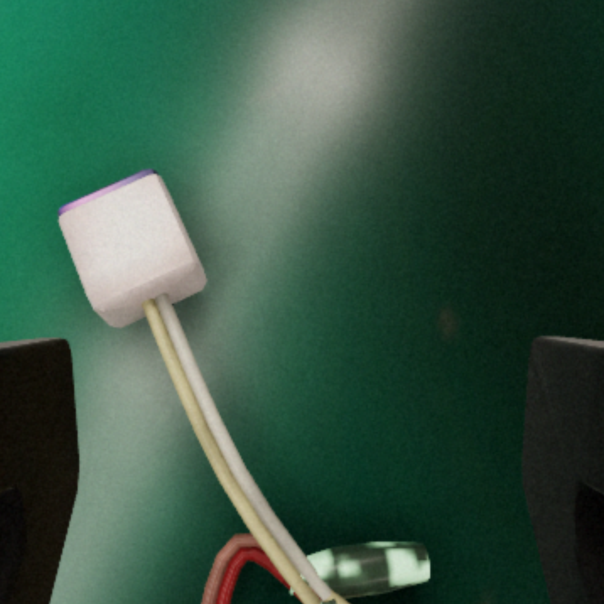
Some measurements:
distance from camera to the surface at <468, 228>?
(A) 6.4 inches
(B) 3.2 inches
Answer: A
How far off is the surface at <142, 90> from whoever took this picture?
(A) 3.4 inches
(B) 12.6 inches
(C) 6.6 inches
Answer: C
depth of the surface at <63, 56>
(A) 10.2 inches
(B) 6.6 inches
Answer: B
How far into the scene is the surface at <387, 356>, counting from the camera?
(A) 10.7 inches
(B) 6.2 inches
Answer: B
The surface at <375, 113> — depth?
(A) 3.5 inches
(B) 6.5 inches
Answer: B
